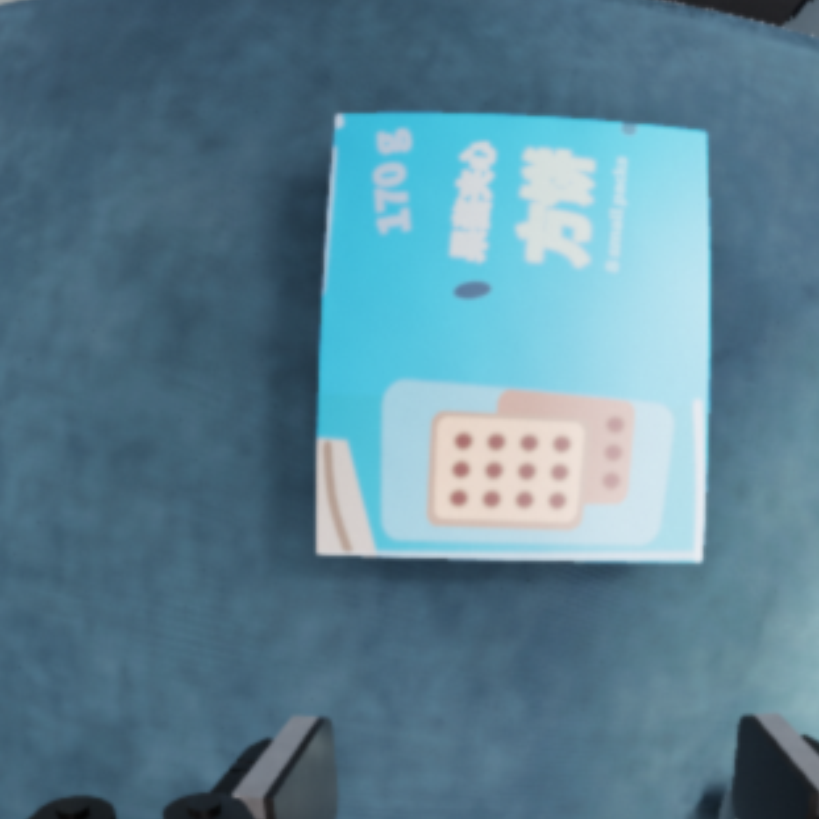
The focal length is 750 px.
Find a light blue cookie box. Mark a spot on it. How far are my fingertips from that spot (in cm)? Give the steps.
Where the fingertips would meet: pixel (536, 761), depth ≈ 13.9 cm
Light blue cookie box: pixel (464, 317), depth ≈ 25.6 cm
Ahead = object depth - fingertip depth = 25.6 - 13.9 = 11.7 cm
Right of the fingertips ≈ -2.1 cm
Down from the fingertips ≈ -11.2 cm
Distance = sqrt(ahead^2 + right^2 + down^2) = sqrt(11.7^2 + (-2.1)^2 + (-11.2)^2) = 16.3 cm
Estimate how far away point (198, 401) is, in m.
0.308
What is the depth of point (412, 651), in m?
0.320
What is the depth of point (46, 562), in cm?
31.3
